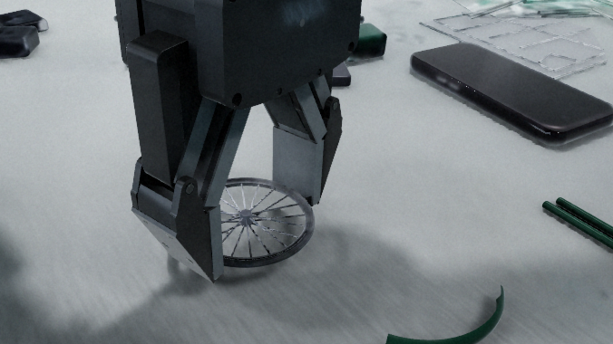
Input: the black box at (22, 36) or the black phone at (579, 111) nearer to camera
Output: the black phone
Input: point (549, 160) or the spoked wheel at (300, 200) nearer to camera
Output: the spoked wheel at (300, 200)
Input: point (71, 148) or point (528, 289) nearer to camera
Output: point (528, 289)
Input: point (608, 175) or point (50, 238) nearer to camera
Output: point (50, 238)
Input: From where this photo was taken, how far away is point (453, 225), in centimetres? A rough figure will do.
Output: 29 centimetres
